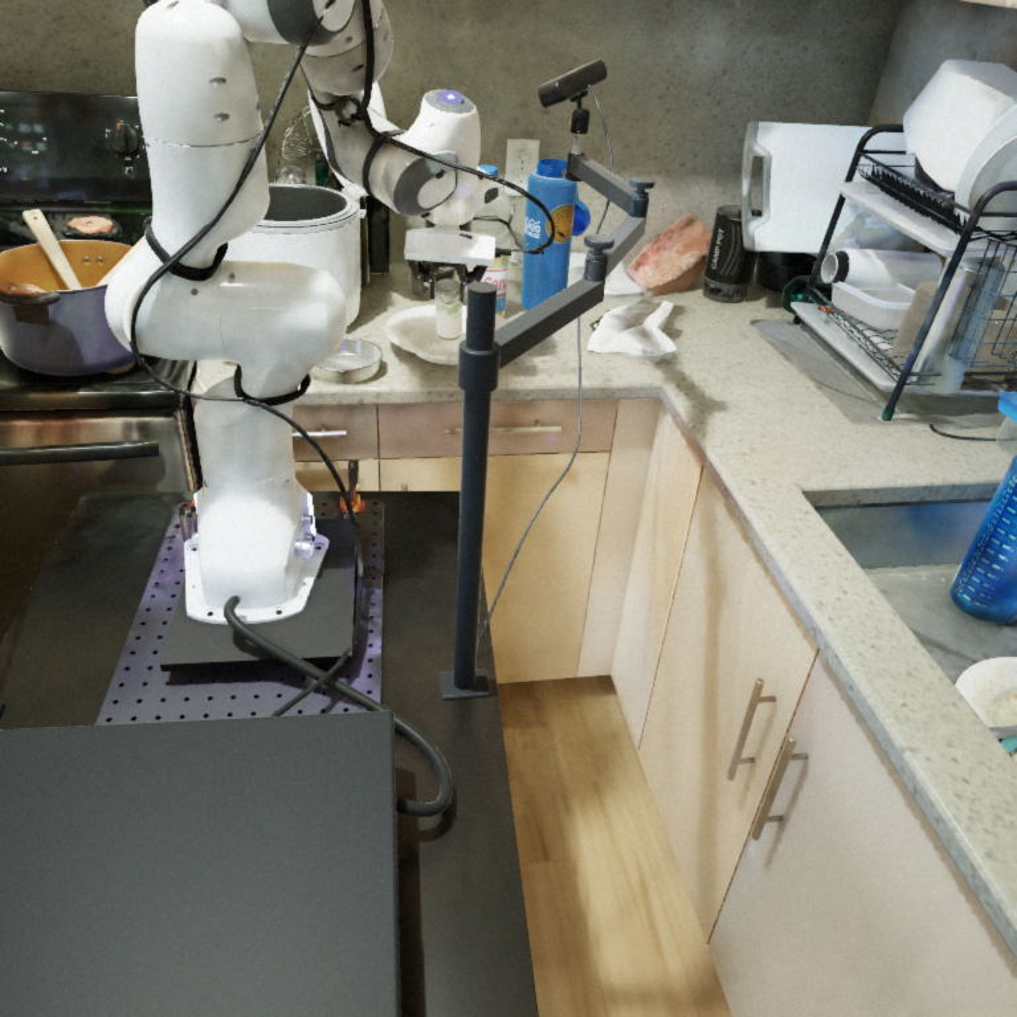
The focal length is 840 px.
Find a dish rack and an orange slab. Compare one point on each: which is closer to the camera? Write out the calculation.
Dish rack: pixel (928, 228), depth: about 139.1 cm
Orange slab: pixel (682, 264), depth: about 178.8 cm
Depths: 139.1 < 178.8
Closer: dish rack
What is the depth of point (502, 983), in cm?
72.8
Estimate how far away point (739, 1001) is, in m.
1.298
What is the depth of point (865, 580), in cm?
103.3
